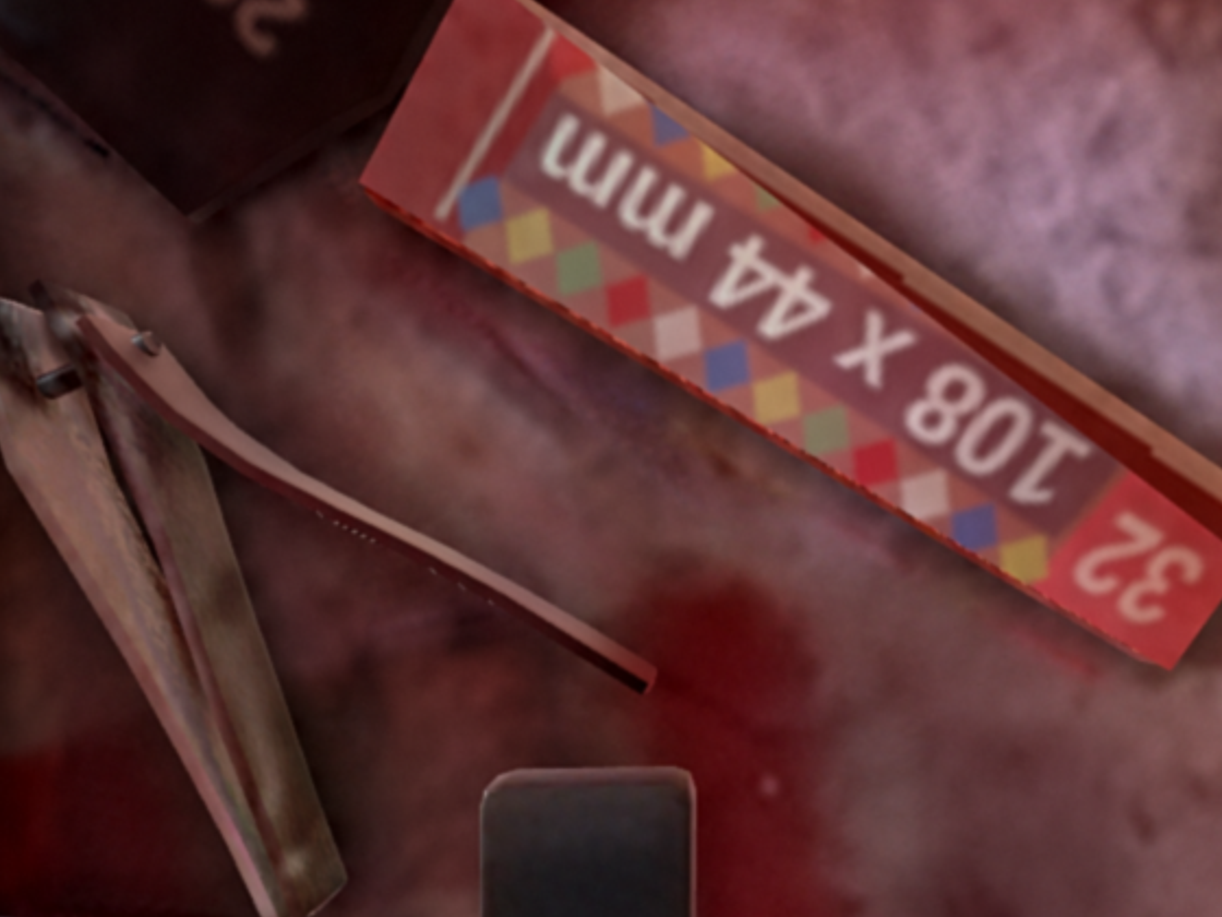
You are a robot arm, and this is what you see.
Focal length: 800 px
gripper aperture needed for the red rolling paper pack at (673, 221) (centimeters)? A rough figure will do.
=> 3 cm.
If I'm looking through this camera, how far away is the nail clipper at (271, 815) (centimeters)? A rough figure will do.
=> 8 cm.
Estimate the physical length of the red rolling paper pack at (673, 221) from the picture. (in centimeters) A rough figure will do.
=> 11 cm.
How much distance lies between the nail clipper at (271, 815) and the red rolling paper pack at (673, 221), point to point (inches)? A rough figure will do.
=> 3 in.
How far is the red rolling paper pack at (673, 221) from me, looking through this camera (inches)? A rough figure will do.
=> 3 in.
